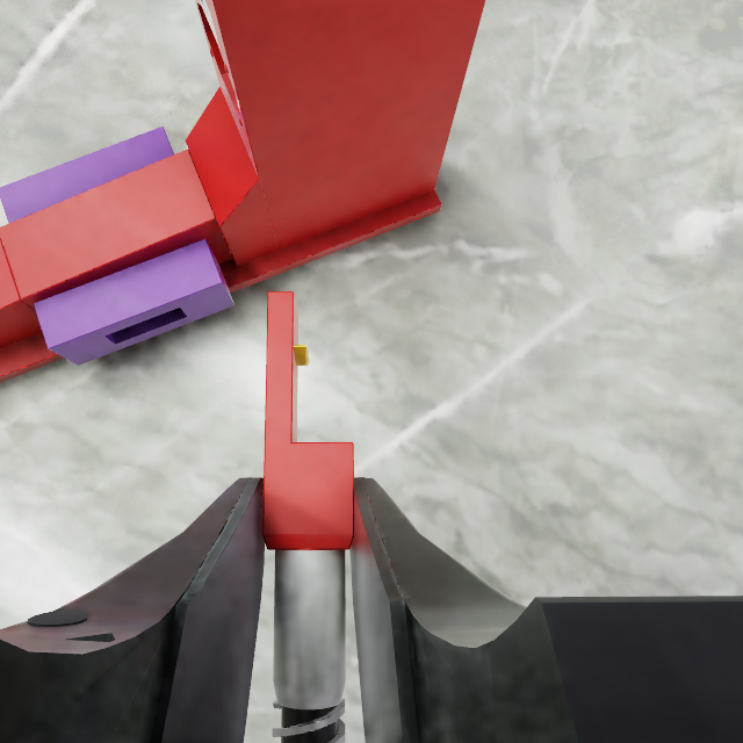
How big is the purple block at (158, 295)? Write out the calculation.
Actual size ≈ 5.5 cm
Opposite edges: (44, 338), (221, 272)
Size in the image = √((221 − 44)² + (338 − 272)²) = 189 px
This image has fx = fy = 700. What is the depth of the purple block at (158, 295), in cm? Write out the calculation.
Distance = focal length × actual size ÷ size in the image = 700 × 5.5 ÷ 189 = 20.4 cm
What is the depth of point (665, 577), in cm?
21.6
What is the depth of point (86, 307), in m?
0.20
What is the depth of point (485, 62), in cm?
25.3
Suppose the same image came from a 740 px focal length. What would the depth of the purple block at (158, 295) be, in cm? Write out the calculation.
Distance = focal length × actual size ÷ size in the image = 740 × 5.5 ÷ 189 = 21.5 cm
